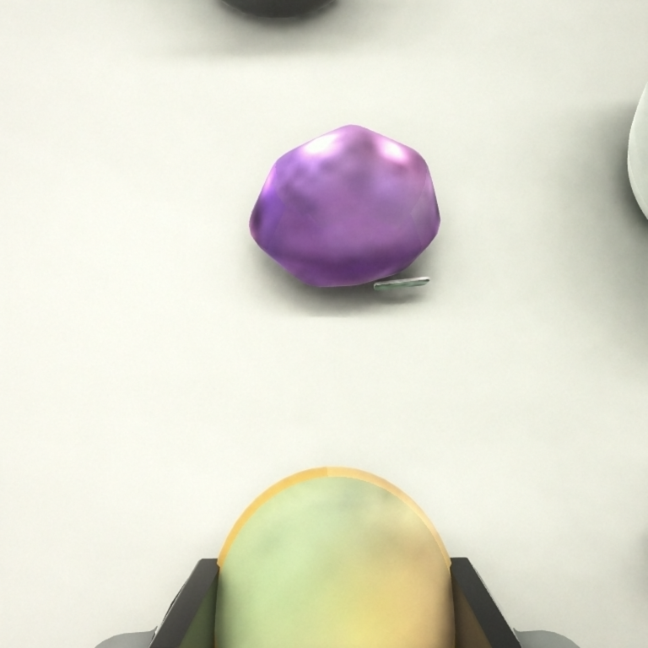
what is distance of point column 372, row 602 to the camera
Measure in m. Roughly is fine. It's roughly 0.10 m from the lens.
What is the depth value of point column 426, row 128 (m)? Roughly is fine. Maybe 0.24 m.
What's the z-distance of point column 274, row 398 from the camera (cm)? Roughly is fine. I'd say 19 cm.
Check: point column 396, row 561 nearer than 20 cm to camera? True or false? True.
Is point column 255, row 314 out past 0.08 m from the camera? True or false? True.
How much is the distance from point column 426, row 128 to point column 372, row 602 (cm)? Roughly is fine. Just about 23 cm.
